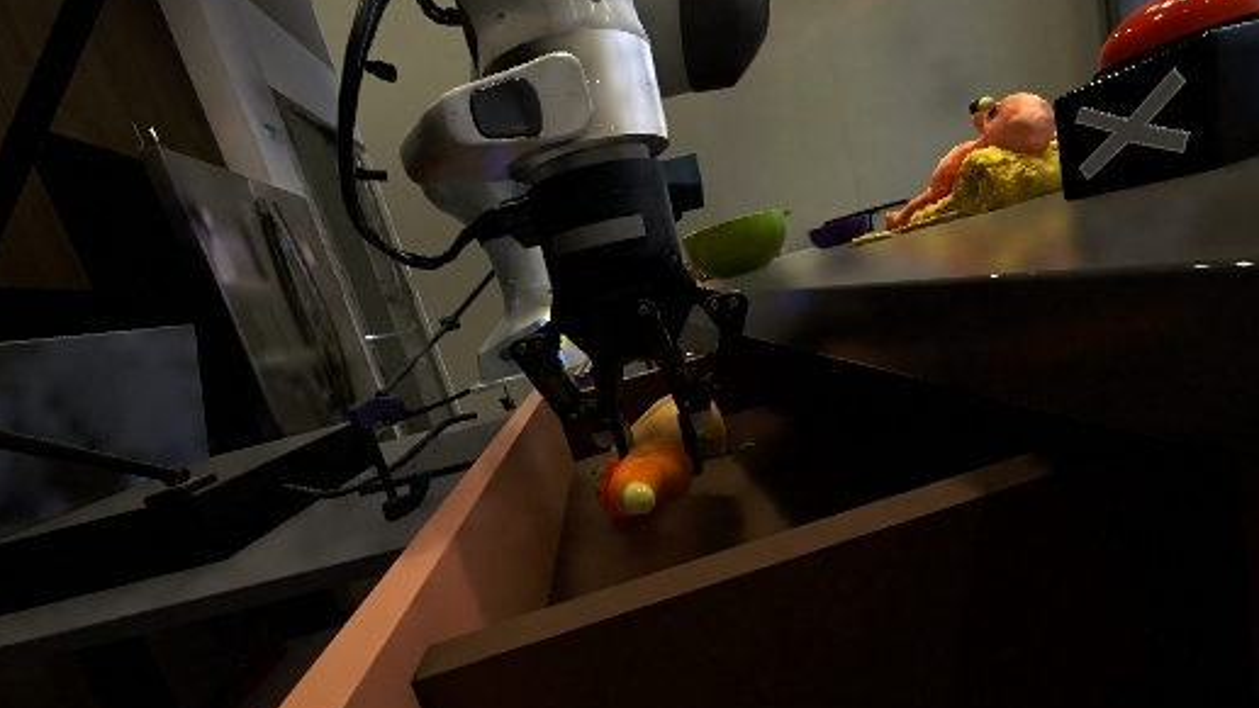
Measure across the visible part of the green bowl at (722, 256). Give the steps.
True size ~ 17.0 cm
Edge pixels: (689, 262), (786, 232)
Size in pixels = sqrt((786 - 689)**2 + (262 - 232)**2) = 102 px
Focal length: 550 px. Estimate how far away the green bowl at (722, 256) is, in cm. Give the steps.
Distance = focal length * true size / size in pixels = 550 * 17.0 / 102 = 91.7 cm
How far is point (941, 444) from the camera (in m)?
0.372
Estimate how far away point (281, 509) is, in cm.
77.2
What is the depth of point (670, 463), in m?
0.282
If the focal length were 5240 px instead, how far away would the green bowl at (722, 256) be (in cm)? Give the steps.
Distance = focal length * true size / size in pixels = 5240 * 17.0 / 102 = 873.3 cm
